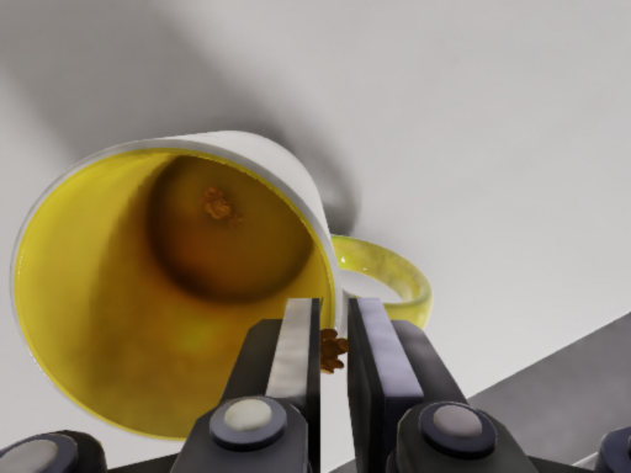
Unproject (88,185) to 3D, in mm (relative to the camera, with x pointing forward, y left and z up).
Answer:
(107, 57, 13)

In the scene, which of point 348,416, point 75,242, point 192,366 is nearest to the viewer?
point 75,242

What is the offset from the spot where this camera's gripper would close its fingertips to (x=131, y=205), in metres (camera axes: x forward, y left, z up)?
(0.074, 0.075, 0.035)

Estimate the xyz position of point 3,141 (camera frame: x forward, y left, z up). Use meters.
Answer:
(0.184, 0.136, 0.042)

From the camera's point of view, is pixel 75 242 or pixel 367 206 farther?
pixel 367 206

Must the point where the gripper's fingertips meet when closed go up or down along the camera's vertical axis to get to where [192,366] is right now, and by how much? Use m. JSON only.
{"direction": "down", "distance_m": 0.022}

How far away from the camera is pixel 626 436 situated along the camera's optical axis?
0.135 feet

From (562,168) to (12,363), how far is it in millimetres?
283

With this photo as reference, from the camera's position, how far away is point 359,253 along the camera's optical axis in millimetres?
184

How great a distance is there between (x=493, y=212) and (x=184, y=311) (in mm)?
148

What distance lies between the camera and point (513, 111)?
0.19 m

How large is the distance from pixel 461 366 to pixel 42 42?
0.24 meters

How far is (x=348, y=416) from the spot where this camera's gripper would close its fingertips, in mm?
157

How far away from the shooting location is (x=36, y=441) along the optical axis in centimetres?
3.8

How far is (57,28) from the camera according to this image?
0.17 m

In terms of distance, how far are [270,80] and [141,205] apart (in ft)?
0.25

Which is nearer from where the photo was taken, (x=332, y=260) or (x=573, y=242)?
(x=332, y=260)

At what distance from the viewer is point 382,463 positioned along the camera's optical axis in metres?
0.05

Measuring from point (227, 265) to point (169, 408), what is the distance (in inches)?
3.18

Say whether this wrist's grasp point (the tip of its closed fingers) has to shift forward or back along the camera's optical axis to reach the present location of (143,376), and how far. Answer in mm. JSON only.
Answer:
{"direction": "forward", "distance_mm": 43}

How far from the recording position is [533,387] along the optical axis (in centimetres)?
41.6

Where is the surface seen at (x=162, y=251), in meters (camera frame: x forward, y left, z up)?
(0.192, 0.070, -0.007)

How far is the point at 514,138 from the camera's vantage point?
0.628ft

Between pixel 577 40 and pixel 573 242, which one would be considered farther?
pixel 573 242

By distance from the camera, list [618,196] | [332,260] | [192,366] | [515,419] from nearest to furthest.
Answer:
[332,260] → [192,366] → [618,196] → [515,419]

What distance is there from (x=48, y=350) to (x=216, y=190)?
9.3 cm

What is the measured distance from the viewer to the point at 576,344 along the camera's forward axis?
0.43 meters
